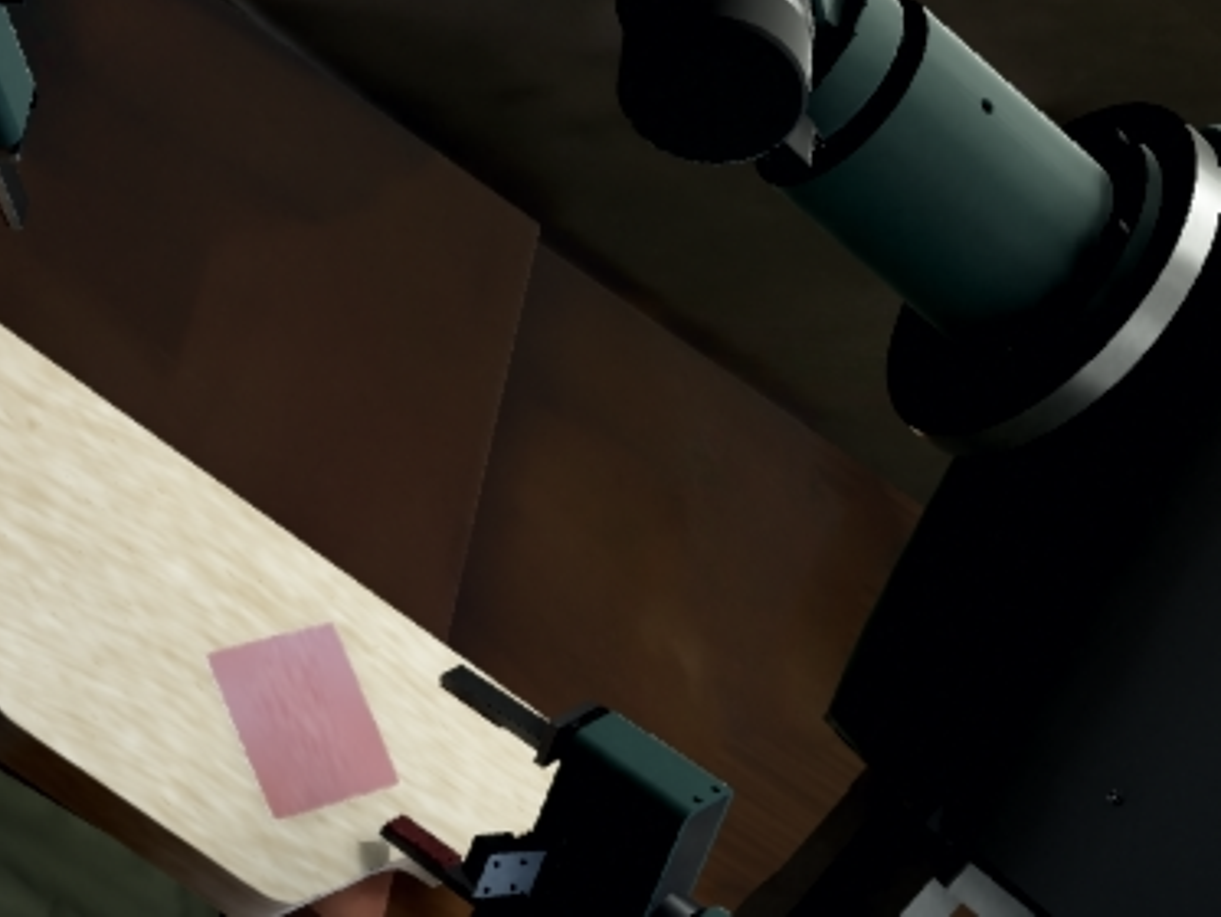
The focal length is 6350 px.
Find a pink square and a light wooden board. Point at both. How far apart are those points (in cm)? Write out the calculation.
Pink square: at (319, 758), depth ≈ 320.1 cm
Light wooden board: at (57, 656), depth ≈ 311.2 cm
Offset across the image ≈ 13.9 cm
Depth offset = 320.1 - 311.2 = 8.9 cm
Straight-line distance = sqrt(offset across the image^2 + depth offset^2) = sqrt(13.9^2 + 8.9^2) = 16.5 cm
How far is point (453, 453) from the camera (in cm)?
341.7
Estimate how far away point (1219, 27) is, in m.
3.39
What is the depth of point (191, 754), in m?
3.15
